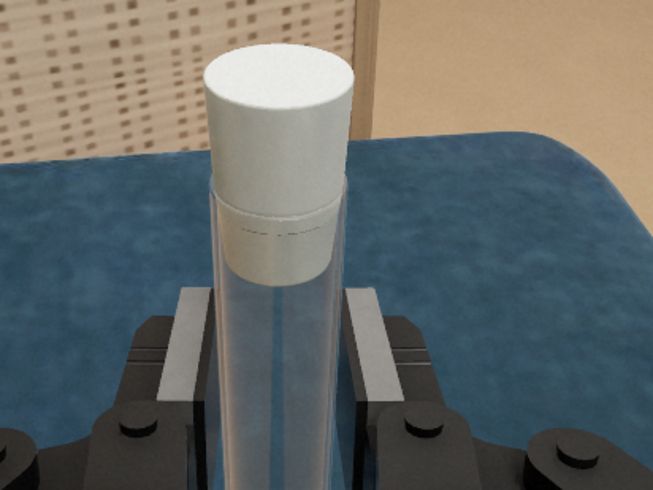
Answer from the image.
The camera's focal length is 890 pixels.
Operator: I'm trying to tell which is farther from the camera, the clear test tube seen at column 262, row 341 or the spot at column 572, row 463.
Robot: clear test tube seen at column 262, row 341
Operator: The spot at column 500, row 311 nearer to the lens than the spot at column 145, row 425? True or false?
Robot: False.
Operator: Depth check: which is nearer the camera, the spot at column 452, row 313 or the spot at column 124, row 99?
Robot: spot at column 452, row 313
